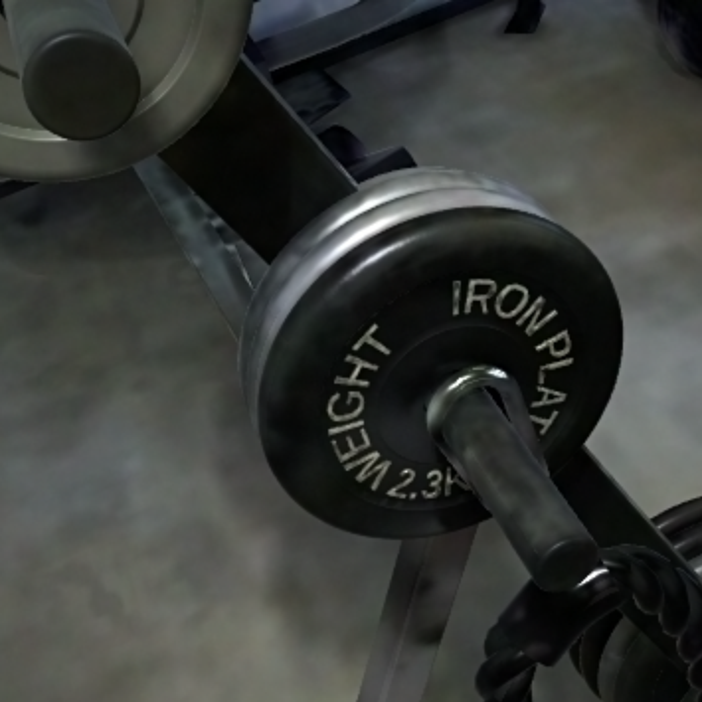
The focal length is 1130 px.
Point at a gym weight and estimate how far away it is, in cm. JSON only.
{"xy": [546, 291], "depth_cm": 46.2}
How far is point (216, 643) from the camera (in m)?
1.45
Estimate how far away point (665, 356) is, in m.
1.64
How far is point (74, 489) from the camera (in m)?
1.74
